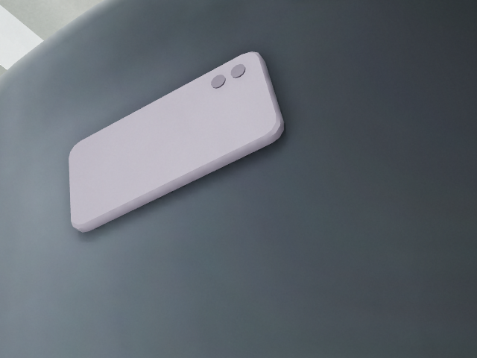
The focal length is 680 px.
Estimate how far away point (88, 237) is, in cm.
42.6
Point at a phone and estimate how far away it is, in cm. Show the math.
Location: (164, 127)
Endpoints: (70, 188), (274, 90)
Apparent span = sqrt((274 - 70)**2 + (188 - 90)**2) = 226 px
True span ~ 14.7 cm
Distance from the camera = focal length * true span / apparent span = 680 * 14.7 / 226 = 44.2 cm
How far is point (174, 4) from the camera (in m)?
0.50
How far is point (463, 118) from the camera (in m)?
0.33
